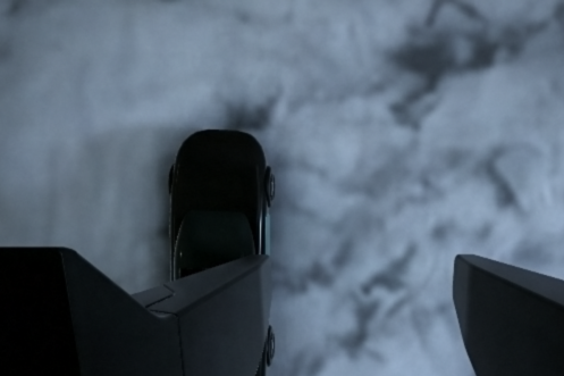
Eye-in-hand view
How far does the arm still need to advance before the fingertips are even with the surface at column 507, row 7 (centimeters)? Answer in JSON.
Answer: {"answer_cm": 4}
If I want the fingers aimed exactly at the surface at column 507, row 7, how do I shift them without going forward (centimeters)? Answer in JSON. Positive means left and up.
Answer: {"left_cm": -4, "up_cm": 6}
